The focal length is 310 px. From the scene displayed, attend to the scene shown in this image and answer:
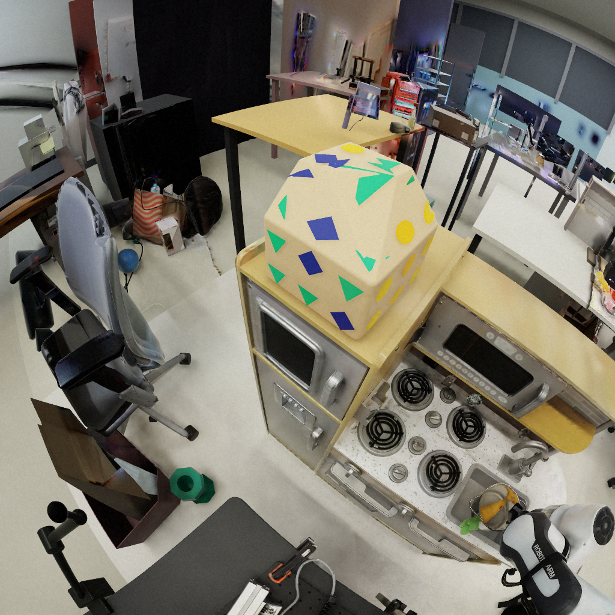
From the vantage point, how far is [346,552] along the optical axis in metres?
0.967

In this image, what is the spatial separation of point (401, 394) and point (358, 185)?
64.1cm

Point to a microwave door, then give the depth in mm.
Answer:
(483, 346), 532 mm

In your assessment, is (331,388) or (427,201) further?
(331,388)

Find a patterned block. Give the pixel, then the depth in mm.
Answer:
(348, 192), 347 mm

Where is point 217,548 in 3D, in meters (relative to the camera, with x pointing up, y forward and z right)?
(-0.462, 0.451, -0.173)

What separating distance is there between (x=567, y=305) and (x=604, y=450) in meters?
1.012

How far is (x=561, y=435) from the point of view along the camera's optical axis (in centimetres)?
50.7

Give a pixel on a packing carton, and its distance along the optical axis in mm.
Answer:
(80, 454), 653 mm

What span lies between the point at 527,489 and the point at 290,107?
6.149 ft

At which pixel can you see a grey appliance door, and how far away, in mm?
[333, 372], 475 mm

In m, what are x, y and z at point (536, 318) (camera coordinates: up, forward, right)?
(-0.021, 0.492, 0.448)

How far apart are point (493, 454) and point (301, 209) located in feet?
2.789

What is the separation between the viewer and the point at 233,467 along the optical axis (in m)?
1.170

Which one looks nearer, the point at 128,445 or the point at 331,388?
the point at 331,388

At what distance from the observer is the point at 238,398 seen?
4.507 ft

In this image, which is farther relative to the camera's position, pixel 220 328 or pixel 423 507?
pixel 220 328

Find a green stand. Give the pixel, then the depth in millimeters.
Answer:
[187,484], 985 millimeters

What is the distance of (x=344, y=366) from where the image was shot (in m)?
0.451

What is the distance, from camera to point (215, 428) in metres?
1.273

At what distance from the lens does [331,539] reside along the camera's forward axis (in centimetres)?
100.1

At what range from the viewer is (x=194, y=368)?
57.09 inches
